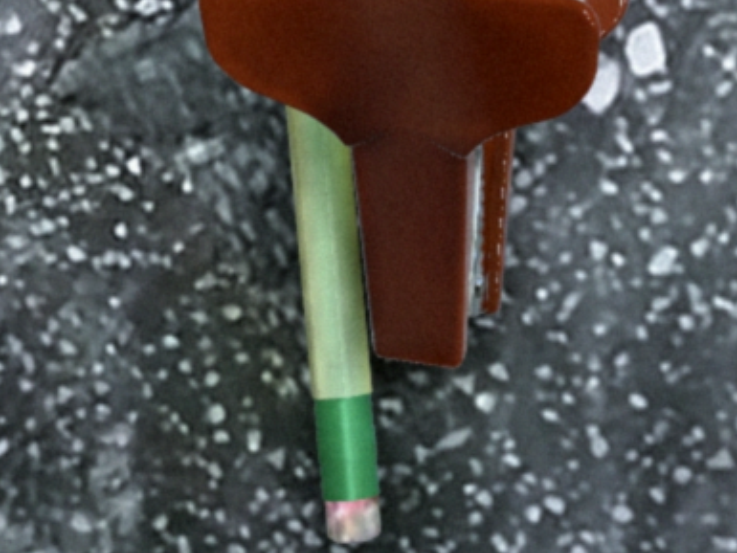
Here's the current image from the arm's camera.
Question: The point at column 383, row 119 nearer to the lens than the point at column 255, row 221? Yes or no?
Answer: yes

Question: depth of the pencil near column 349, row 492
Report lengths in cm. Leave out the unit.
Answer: 13.4

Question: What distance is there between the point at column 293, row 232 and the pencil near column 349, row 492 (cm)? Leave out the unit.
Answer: 3.6

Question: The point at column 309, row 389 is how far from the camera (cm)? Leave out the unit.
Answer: 14.4

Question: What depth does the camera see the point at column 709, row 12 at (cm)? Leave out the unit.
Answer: 12.6

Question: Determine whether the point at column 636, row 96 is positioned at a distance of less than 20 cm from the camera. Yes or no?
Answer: yes

